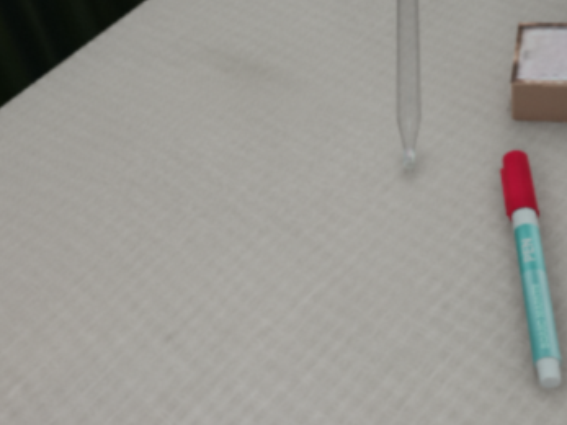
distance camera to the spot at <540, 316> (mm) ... 476
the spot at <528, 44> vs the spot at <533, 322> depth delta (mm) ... 114
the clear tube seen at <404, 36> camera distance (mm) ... 641
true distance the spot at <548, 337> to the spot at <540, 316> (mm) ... 13
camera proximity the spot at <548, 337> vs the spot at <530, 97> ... spot at <548, 337>
